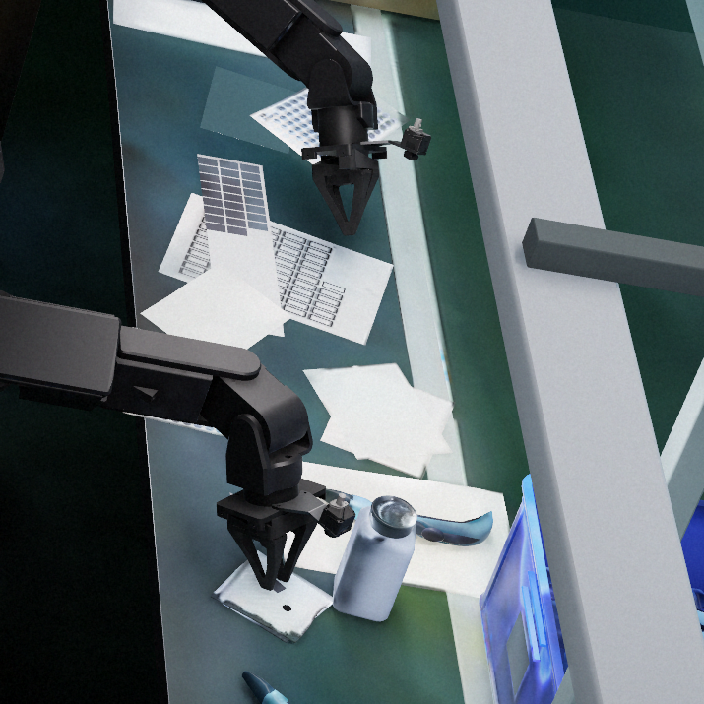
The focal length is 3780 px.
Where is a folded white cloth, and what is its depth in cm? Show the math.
Pixel: (245, 591)
Edge pixels: (233, 572), (313, 621)
Size in pixels = sqrt((313 - 233)^2 + (621 - 572)^2) = 94 px
True size ≈ 9.8 cm
Depth = focal length * true size / size in pixels = 3780 * 9.8 / 94 = 394.1 cm
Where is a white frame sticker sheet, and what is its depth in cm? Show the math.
Pixel: (357, 306)
Edge pixels: (275, 268), (379, 305)
Size in pixels = sqrt((379 - 275)^2 + (305 - 268)^2) = 110 px
True size ≈ 12.6 cm
Depth = focal length * true size / size in pixels = 3780 * 12.6 / 110 = 433.0 cm
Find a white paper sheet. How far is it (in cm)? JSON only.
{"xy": [222, 318], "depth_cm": 422.8}
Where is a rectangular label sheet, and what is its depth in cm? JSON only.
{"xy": [228, 241], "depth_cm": 434.3}
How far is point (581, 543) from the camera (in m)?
2.890
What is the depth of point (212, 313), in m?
4.229
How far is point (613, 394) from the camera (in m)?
3.050
